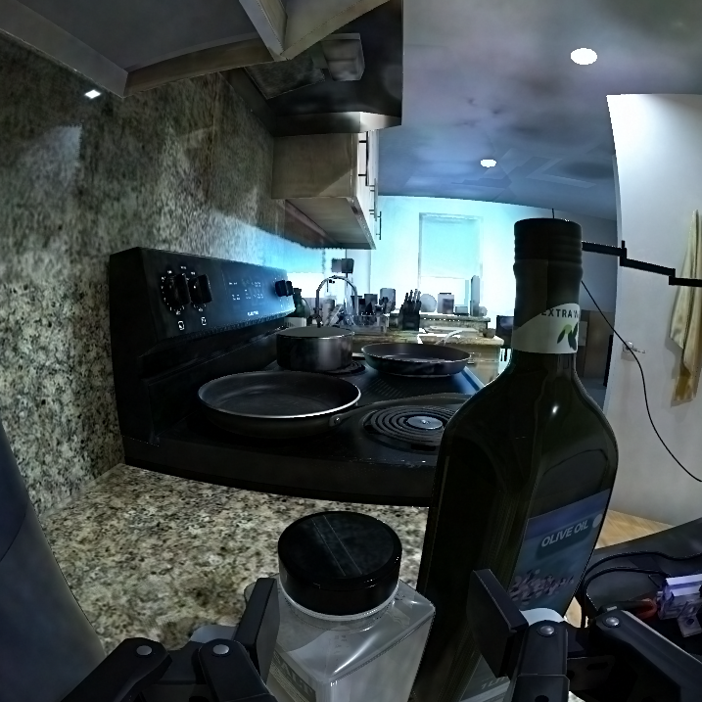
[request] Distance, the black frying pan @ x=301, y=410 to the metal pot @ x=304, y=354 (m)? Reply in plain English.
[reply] I'd say 0.312 meters.
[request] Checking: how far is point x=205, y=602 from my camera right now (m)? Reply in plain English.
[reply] The depth is 0.265 meters.
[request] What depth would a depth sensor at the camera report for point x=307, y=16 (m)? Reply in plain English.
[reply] Maybe 0.318 meters.
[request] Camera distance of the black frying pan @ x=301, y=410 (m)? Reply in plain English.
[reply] The camera is 0.633 meters from the black frying pan @ x=301, y=410.
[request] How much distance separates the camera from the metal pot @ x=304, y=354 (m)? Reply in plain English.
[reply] I'd estimate 0.929 meters.
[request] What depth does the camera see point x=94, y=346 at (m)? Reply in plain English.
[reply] Maybe 0.449 meters.
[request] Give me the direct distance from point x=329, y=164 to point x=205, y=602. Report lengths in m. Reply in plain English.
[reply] Looks like 1.215 meters.
